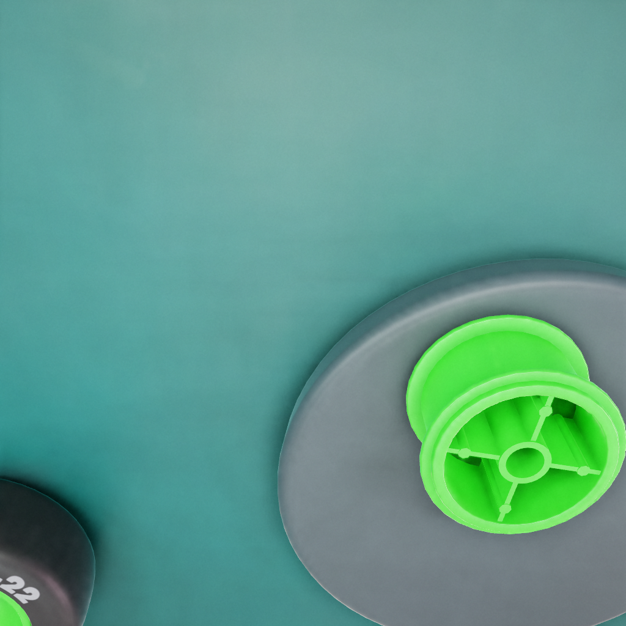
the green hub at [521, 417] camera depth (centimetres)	12.7
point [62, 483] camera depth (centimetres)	17.0
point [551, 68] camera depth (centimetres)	12.6
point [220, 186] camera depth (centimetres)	13.5
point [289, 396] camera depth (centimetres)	15.9
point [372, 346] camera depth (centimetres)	13.8
